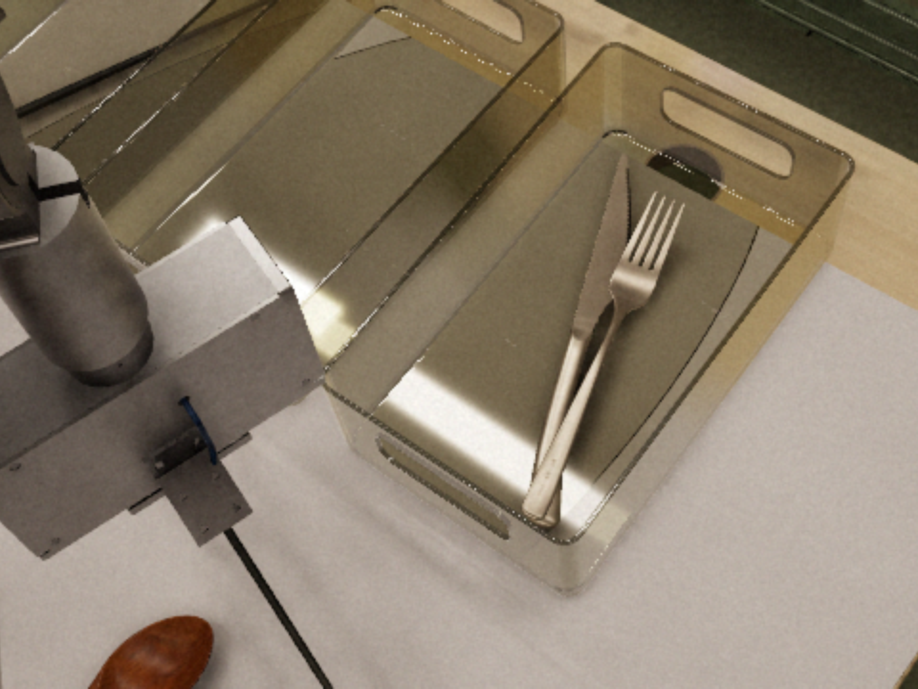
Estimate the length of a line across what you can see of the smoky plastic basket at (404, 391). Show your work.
Real size ~ 27.2 cm
Edge pixels: (432, 508), (733, 97)
Size in pixels = sqrt((733 - 432)**2 + (508 - 97)**2) = 509 px
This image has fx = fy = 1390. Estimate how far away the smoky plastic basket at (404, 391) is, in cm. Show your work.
Distance = focal length * real size / size in pixels = 1390 * 27.2 / 509 = 74.3 cm
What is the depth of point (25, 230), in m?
0.438
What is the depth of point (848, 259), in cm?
78.8
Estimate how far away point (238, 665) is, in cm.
69.7
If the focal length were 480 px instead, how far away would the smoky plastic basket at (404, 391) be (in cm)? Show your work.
Distance = focal length * real size / size in pixels = 480 * 27.2 / 509 = 25.7 cm
